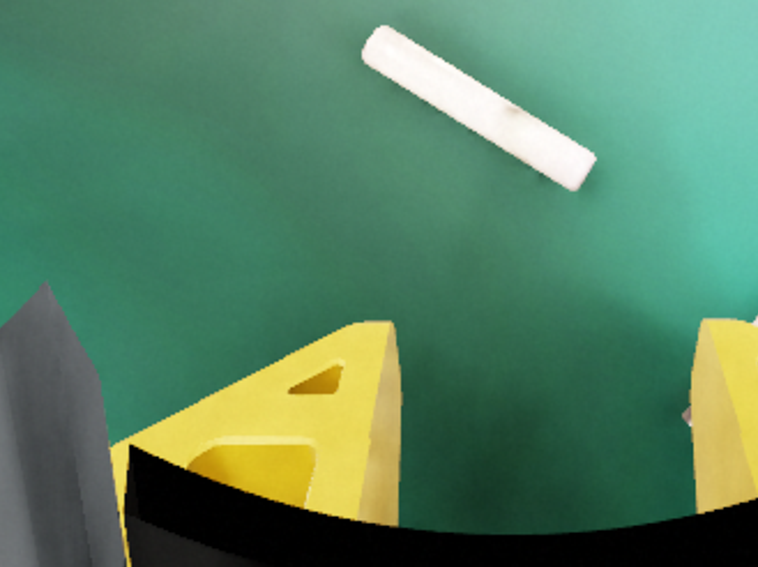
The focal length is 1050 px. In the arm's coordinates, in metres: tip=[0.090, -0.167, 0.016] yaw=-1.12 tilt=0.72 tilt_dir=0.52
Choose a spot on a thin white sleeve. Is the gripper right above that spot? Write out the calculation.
Thin white sleeve: at (404, 61)
Spot straight below the gripper: (554, 295)
Error right in the picture ≈ -0.018 m
Error up in the picture ≈ 0.031 m
Picture right, in the arm's axes = (cos(yaw), sin(yaw)) = (cos(-1.12), sin(-1.12)) = (0.436, -0.900)
Picture up, in the arm's axes = (-sin(yaw), cos(yaw)) = (0.900, 0.436)
Move = error right * picture right + error up * picture up = -0.018 * (0.436, -0.900) + 0.031 * (0.900, 0.436) = (0.020, 0.030) m
Goal = tip + move = (0.090, -0.167) + (0.020, 0.030) = (0.110, -0.137) m
Distance to move = sqrt(0.020^2 + 0.030^2) = 0.036 m
Lined up (within 0.02 m)? 0.036 >= 0.02, so no
